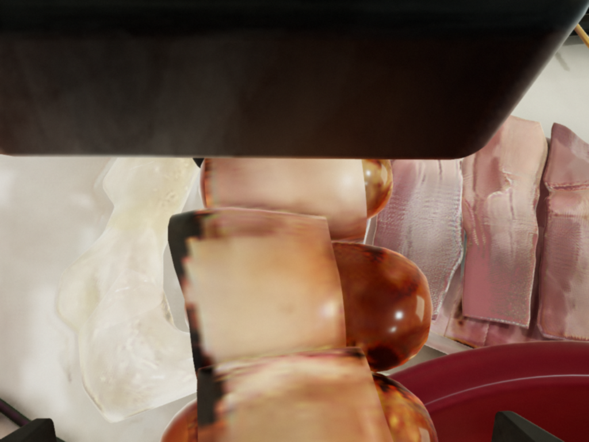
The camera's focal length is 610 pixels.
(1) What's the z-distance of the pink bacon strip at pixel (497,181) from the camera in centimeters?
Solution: 34.4 cm
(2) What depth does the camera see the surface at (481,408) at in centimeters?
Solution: 19.5 cm
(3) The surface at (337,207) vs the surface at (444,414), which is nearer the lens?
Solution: the surface at (337,207)
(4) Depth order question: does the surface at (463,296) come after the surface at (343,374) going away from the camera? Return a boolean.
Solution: true
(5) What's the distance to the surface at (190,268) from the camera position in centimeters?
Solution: 12.4 cm
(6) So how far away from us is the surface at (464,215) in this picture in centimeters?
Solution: 32.8 cm
